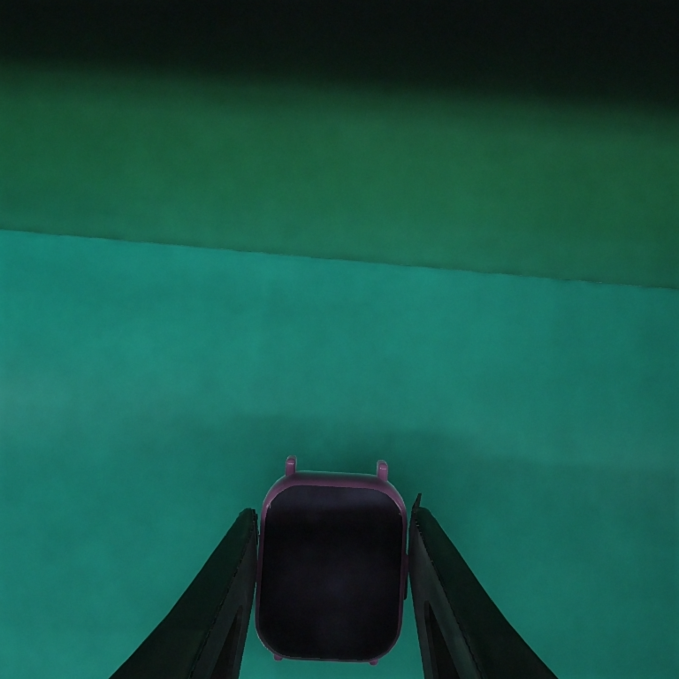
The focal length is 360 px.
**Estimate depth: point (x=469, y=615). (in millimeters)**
Estimated at 61 millimeters.

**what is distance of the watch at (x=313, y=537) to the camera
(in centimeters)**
Around 8.8 centimeters.

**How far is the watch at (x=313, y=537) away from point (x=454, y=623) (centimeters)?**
It comes to 3.7 centimeters.

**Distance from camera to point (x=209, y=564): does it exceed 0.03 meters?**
Yes.

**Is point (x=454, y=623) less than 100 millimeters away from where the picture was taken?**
Yes.

